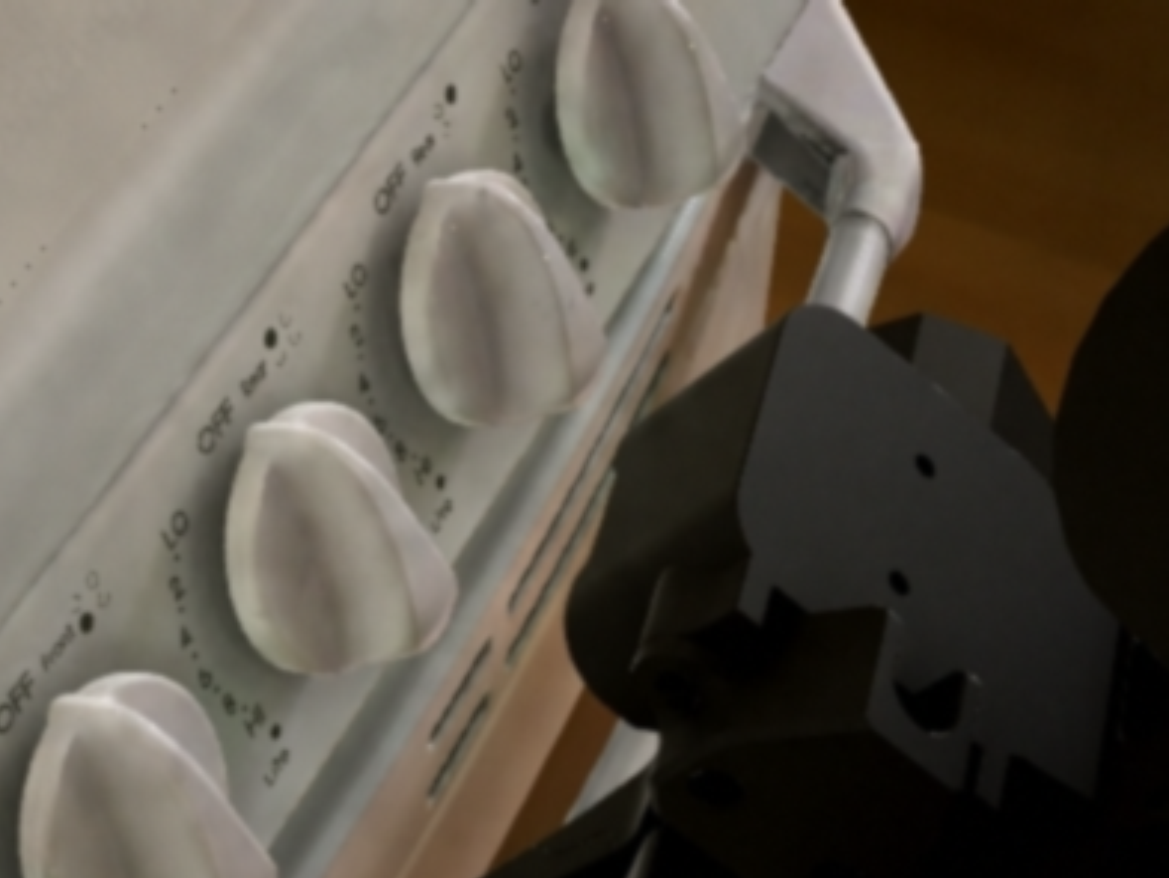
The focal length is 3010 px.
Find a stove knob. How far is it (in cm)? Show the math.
Location: (495, 254)
Endpoints: (430, 181), (536, 416)
Size in the image = sqrt((536 - 430)^2 + (416 - 181)^2) = 258 px
Physical size: about 5.2 cm
Distance from the camera = focal length * physical size / size in the image = 3010 * 5.2 / 258 = 60.7 cm
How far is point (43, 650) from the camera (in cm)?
51.7
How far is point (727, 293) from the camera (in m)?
0.82
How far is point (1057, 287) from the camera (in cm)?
181.0
